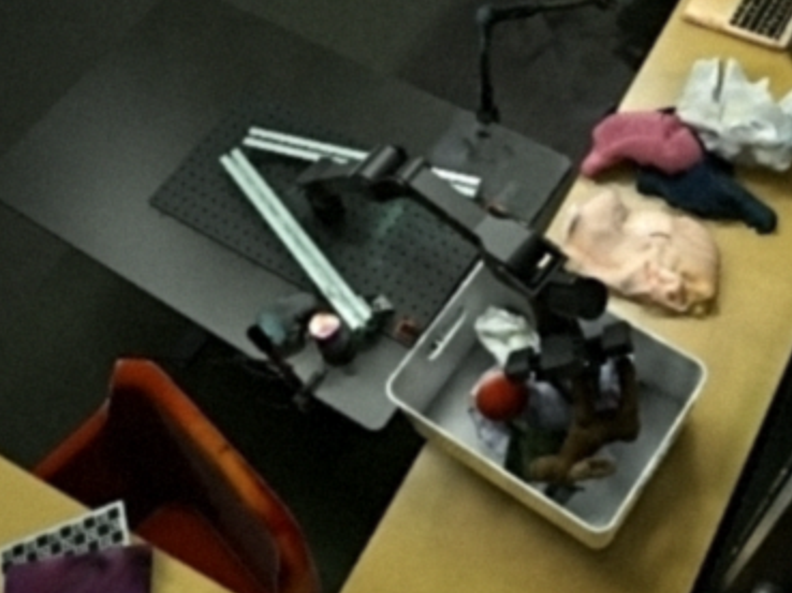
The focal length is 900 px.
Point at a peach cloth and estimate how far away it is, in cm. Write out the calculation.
Location: (627, 256)
Edge pixels: (562, 225), (718, 281)
Apparent size = sqrt((718 - 562)**2 + (281 - 225)**2) = 166 px
Real size ~ 27.3 cm
Distance = focal length * real size / apparent size = 900 * 27.3 / 166 = 148.0 cm
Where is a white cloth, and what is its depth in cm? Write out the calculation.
Location: (732, 123)
Edge pixels: (728, 160), (766, 77)
Apparent size = sqrt((766 - 728)**2 + (160 - 77)**2) = 91 px
Real size ~ 16.1 cm
Distance = focal length * real size / apparent size = 900 * 16.1 / 91 = 159.2 cm
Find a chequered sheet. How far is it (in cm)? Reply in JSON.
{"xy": [59, 542], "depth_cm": 142.2}
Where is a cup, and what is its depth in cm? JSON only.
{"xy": [335, 349], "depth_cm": 145.2}
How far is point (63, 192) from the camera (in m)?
1.730
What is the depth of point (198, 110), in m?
1.784
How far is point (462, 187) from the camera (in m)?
1.566
